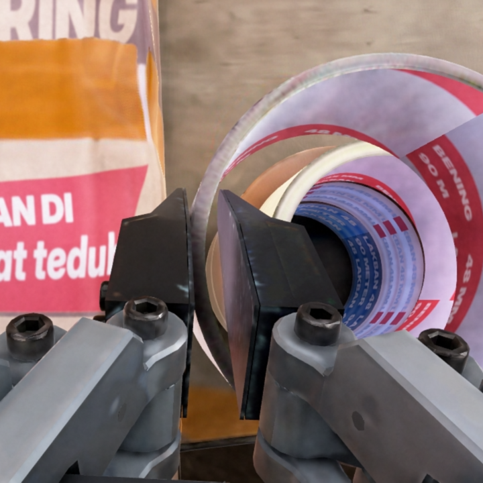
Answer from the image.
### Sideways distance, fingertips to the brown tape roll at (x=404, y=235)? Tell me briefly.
102 millimeters right.

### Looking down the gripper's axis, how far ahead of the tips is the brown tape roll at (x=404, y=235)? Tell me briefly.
Looks like 110 millimeters.

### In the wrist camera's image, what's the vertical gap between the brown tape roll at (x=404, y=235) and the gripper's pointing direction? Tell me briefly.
Target offset 63 millimeters down.

